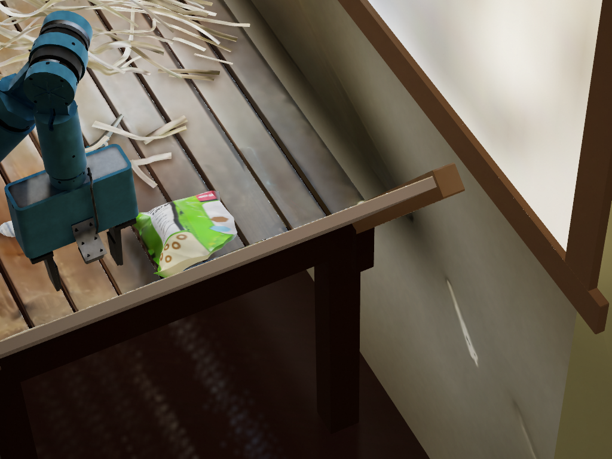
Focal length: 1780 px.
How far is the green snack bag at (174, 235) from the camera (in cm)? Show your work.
Physical size ≈ 11.7 cm
Opposite edges: (146, 248), (228, 212)
Size in the image = √((228 - 146)² + (248 - 212)²) = 90 px
Distance = focal length · physical size / size in the image = 1780 · 11.7 / 90 = 231.4 cm
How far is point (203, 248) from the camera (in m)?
2.275
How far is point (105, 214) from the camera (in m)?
2.061
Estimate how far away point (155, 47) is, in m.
2.544
